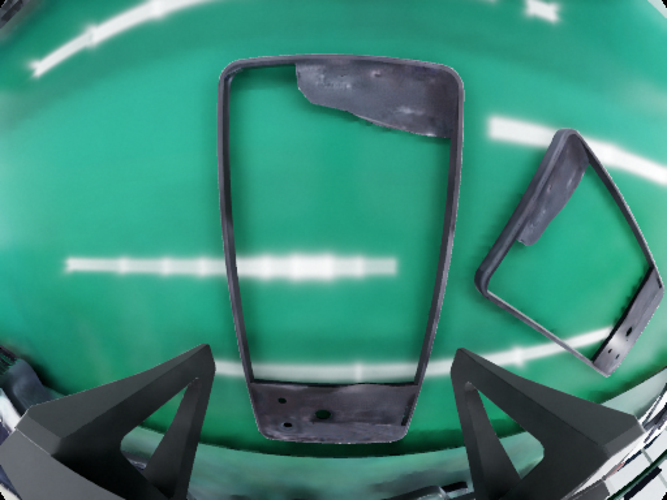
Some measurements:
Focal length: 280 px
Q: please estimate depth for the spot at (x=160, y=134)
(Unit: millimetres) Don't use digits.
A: Eighty-five millimetres.
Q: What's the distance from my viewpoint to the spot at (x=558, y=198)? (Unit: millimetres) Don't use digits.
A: Eighty-six millimetres.
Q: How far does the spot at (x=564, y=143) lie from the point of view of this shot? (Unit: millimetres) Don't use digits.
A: Seventy-seven millimetres.
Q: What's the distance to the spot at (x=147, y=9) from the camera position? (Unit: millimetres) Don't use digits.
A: Sixty-six millimetres.
